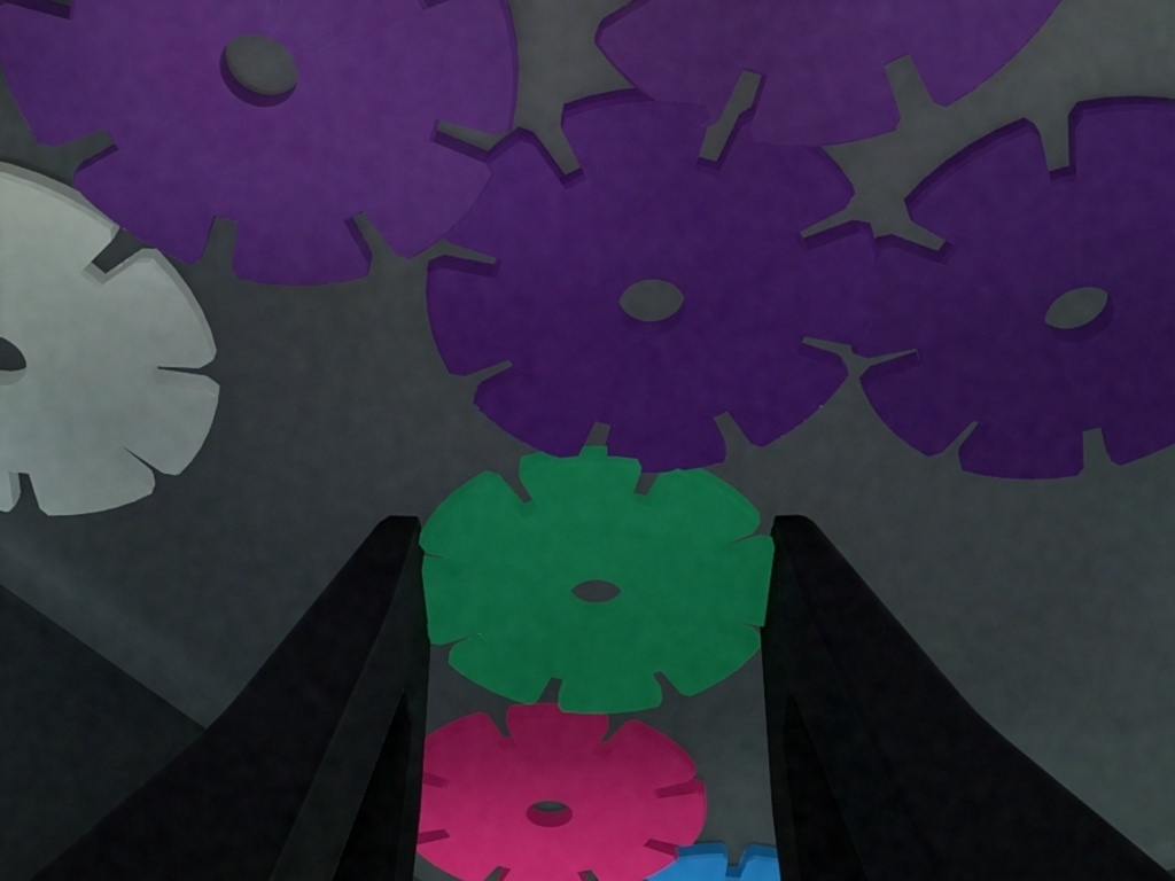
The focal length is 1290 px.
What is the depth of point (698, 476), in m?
0.10
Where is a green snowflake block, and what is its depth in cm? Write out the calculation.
Pixel: (552, 539)
Edges: (423, 579), (769, 579)
Apparent size = 769 - 423 = 346 px
Actual size ~ 3.0 cm
Distance = focal length * actual size / apparent size = 1290 * 3.0 / 346 = 11.2 cm
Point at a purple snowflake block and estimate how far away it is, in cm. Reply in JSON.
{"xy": [1094, 371], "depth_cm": 9.7}
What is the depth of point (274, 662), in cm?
8.5
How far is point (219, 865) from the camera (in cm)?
6.5
